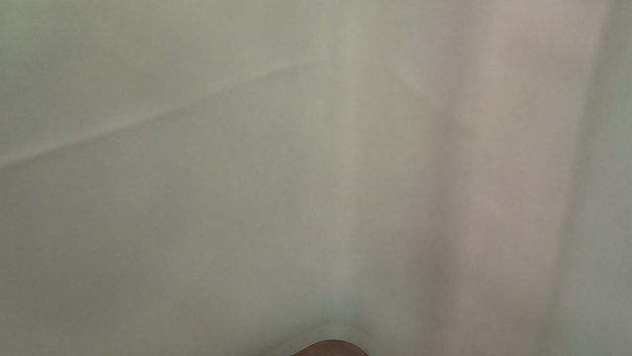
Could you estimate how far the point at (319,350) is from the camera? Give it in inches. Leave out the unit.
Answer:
14
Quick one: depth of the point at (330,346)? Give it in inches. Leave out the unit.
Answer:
14
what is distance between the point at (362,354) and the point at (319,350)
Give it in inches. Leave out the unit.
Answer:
1
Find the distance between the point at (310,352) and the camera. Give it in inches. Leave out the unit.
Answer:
14
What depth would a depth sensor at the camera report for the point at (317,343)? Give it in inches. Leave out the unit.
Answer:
14
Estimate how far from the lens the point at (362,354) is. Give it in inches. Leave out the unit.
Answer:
14
